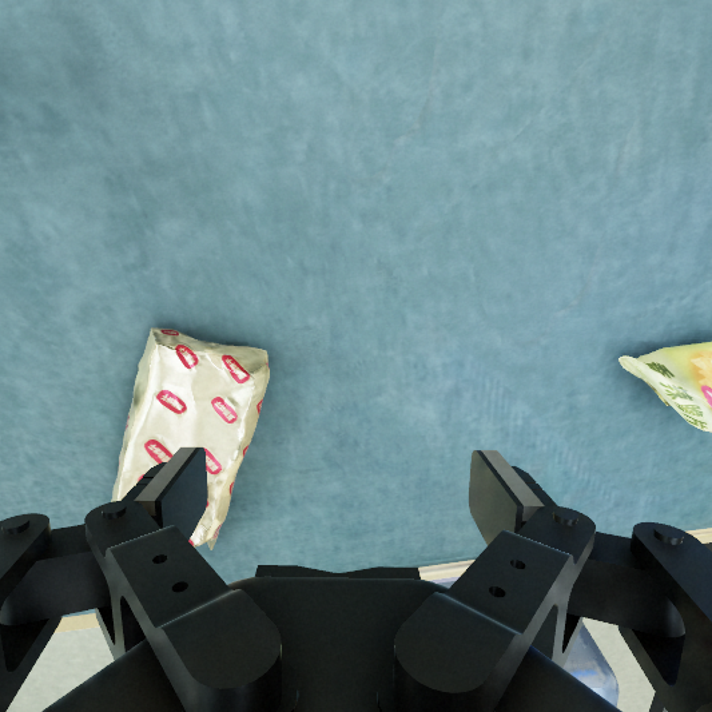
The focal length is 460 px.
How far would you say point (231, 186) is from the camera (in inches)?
10.10

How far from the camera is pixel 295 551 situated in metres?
0.372

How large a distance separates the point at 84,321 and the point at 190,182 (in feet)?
0.359

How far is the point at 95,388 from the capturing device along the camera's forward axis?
294 mm

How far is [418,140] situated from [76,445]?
29.8 cm

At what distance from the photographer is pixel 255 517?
0.353 meters

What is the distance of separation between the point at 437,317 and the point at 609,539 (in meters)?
0.210

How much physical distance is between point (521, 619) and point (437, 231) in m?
0.244

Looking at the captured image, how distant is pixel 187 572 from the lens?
0.074 metres

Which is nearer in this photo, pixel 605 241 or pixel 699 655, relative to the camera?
pixel 699 655

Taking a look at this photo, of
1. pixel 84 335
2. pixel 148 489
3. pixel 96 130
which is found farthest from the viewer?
pixel 84 335

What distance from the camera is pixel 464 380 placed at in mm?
326

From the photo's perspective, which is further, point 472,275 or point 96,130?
point 472,275

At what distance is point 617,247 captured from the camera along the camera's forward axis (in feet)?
0.988

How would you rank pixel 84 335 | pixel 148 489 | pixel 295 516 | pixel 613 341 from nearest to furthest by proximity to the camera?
pixel 148 489 < pixel 84 335 < pixel 613 341 < pixel 295 516

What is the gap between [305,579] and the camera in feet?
0.271

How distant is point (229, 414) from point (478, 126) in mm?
220

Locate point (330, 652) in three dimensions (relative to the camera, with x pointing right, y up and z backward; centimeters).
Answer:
(-0.4, -4.4, -6.7)

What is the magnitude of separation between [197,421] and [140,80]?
18.8 cm

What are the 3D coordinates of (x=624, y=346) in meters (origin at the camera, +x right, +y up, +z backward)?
(0.186, 0.006, -0.331)

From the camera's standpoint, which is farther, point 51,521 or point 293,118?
point 51,521

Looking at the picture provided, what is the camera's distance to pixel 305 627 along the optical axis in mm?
71

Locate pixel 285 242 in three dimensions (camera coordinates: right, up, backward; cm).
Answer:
(-4.3, 6.8, -27.3)
